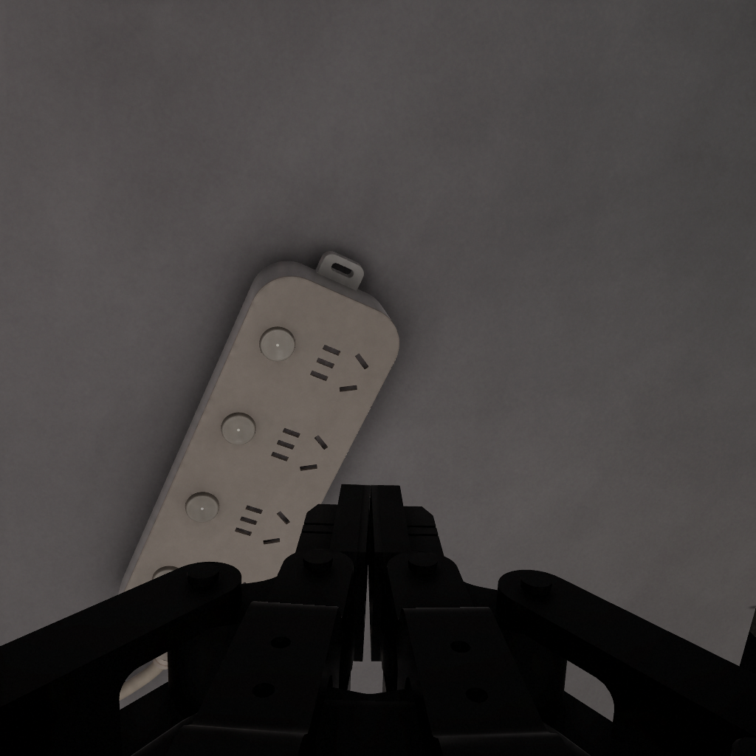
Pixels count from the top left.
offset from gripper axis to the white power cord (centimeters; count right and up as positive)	-11.5, -15.6
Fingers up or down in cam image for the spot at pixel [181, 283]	up
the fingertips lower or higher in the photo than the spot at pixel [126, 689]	higher
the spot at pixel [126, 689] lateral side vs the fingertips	left
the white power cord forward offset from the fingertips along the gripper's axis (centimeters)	17.0
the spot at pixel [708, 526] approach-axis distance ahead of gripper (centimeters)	22.9
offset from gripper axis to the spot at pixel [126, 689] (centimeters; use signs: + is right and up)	-12.9, -16.6
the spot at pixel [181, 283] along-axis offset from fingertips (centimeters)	16.2
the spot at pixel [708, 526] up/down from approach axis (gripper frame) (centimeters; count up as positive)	-10.2
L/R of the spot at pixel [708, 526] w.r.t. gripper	right
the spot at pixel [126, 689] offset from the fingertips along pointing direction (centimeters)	17.2
